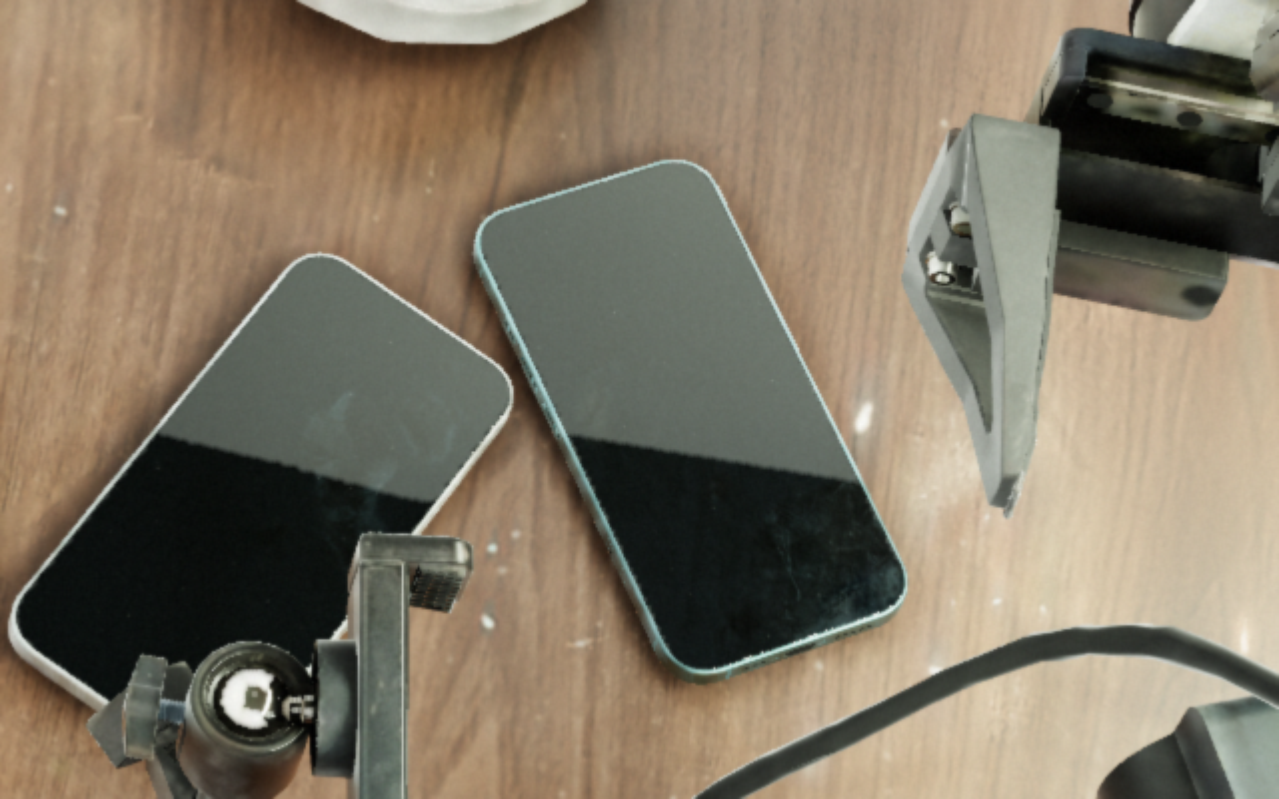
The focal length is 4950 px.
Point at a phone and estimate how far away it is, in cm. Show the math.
Location: (672, 470)
Edge pixels: (571, 473), (805, 365)
Size in pixels = √((805 − 571)² + (473 − 365)²) = 258 px
True size ≈ 7.2 cm
Distance = focal length × true size ÷ size in pixels = 4950 × 7.2 ÷ 258 = 138.1 cm
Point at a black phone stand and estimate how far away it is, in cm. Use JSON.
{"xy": [238, 728], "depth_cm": 103.6}
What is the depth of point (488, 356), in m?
1.324
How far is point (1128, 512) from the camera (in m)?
1.338
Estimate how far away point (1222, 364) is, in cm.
136.8
